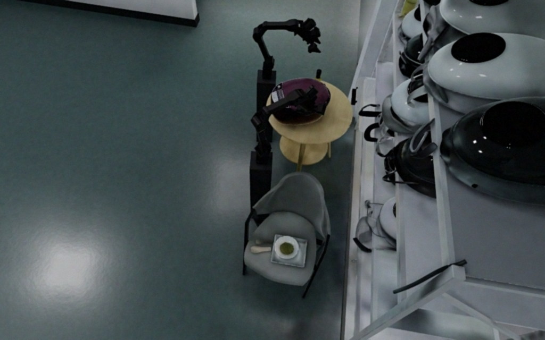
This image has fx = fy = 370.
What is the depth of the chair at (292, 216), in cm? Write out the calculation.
Actual size: about 68.7 cm
Edges: (269, 279), (309, 173)
Size in the image = sqrt((309 - 269)^2 + (279 - 173)^2) = 113 px
Distance = focal length * actual size / size in the image = 370 * 68.7 / 113 = 224.9 cm
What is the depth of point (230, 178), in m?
3.09
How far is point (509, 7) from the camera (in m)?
1.43
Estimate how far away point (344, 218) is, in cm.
292.8
